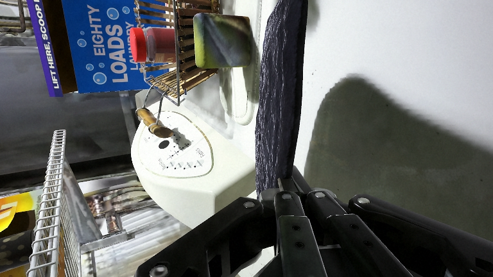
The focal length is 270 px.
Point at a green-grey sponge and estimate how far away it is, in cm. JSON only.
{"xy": [224, 40], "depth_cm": 36.5}
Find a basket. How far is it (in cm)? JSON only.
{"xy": [203, 75], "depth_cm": 46.2}
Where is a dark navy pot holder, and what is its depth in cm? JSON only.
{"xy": [290, 22], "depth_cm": 12.1}
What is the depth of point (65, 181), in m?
0.676
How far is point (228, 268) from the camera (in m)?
0.106
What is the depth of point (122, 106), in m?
1.035
